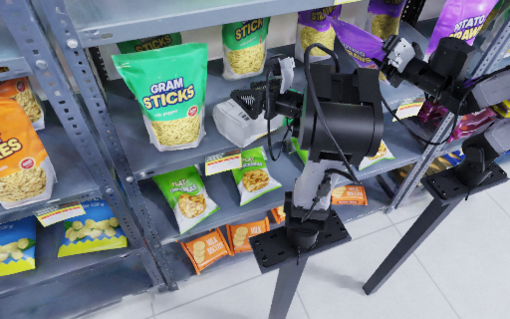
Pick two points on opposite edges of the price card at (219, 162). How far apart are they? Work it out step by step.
Real size ≈ 10.1 cm
Edges: (205, 166), (240, 157)
Size in the image = √((240 - 205)² + (166 - 157)²) = 36 px
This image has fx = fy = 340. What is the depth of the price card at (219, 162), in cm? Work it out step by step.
Distance = focal length × real size / size in the image = 340 × 10.1 / 36 = 95.4 cm
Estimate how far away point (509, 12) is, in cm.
110.7
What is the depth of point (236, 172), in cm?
124.9
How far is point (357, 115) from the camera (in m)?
0.397
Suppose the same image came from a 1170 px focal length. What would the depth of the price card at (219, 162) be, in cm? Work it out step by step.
Distance = focal length × real size / size in the image = 1170 × 10.1 / 36 = 328.2 cm
